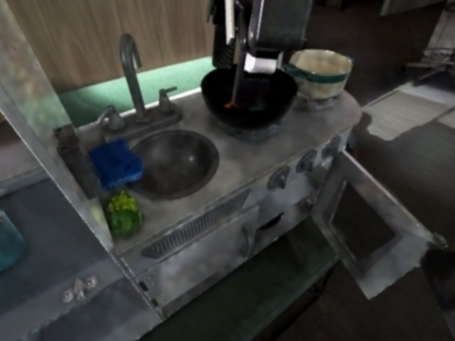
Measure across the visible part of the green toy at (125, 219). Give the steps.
Actual span: about 5.7 cm
Opposite edges: (111, 198), (134, 232)
Span in pixels = sqrt((134 - 111)^2 + (232 - 198)^2) = 41 px
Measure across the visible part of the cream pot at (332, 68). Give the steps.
Actual span: about 12.3 cm
Opposite edges: (285, 65), (345, 81)
Span in pixels = sqrt((345 - 285)^2 + (81 - 65)^2) = 62 px
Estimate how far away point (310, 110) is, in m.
0.52
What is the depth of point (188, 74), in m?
0.88
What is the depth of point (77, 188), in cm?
24.5
